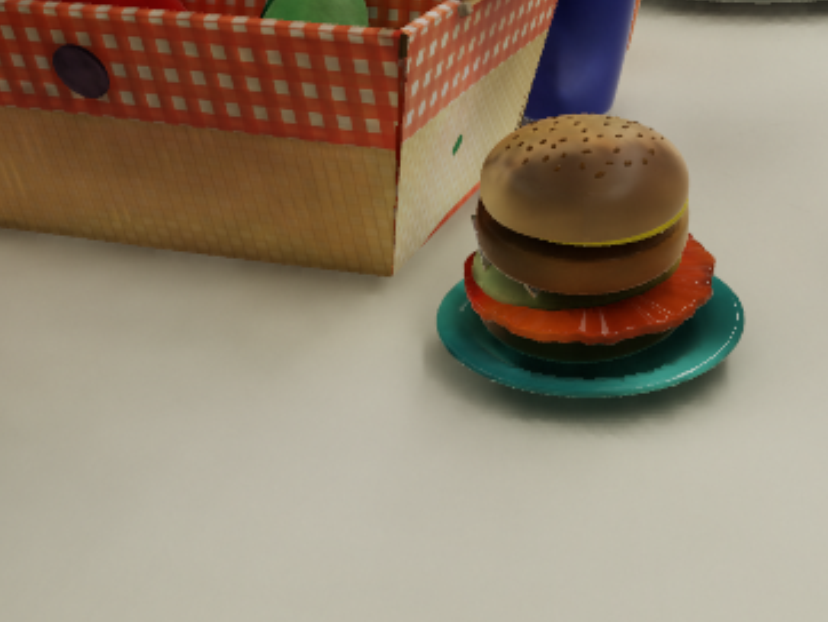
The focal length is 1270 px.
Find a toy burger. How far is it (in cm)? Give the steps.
Location: (550, 286)
Endpoints: (590, 114), (590, 363)
Size in pixels = 363 − 114 = 249 px
Real size ≈ 7.7 cm
Depth = focal length × real size / size in pixels = 1270 × 7.7 / 249 = 39.3 cm
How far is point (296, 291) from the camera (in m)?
0.456
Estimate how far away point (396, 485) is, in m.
0.347
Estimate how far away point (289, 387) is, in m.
0.395
